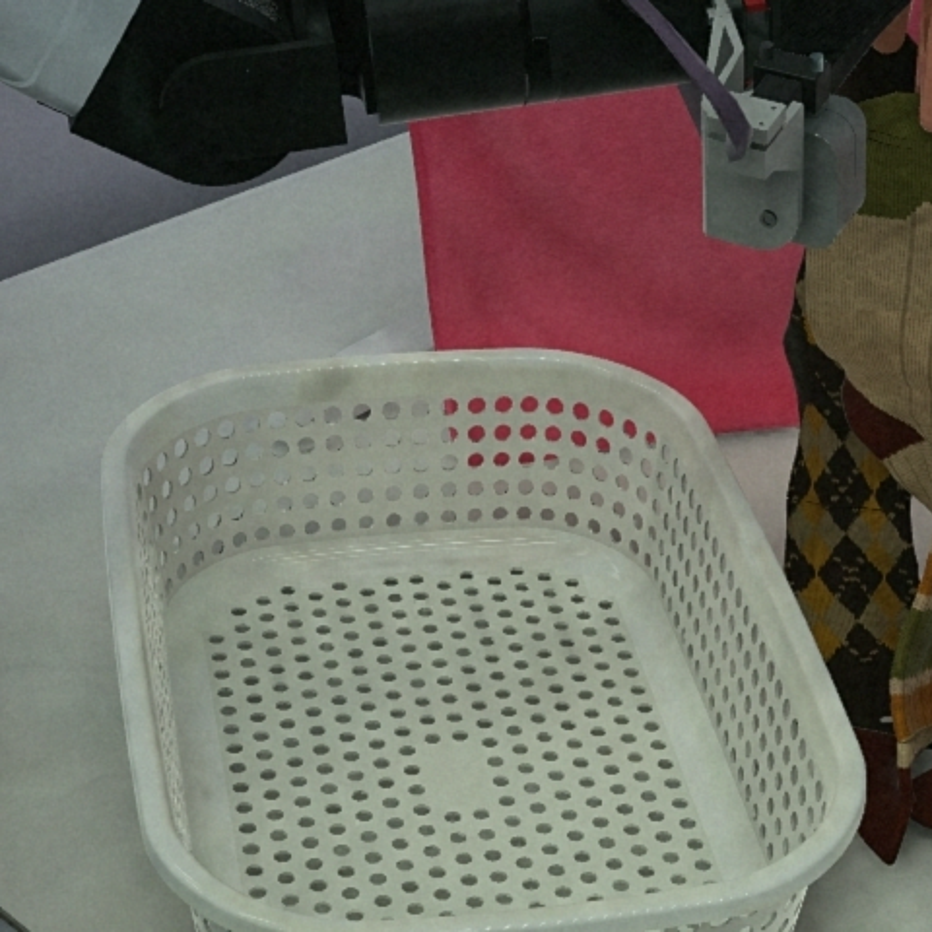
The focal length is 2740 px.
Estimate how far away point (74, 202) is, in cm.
141.2
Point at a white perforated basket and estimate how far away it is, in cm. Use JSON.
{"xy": [752, 899], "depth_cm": 87.4}
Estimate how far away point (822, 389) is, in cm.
110.9
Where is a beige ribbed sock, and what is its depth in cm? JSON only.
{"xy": [923, 247], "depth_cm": 99.1}
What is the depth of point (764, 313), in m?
1.275
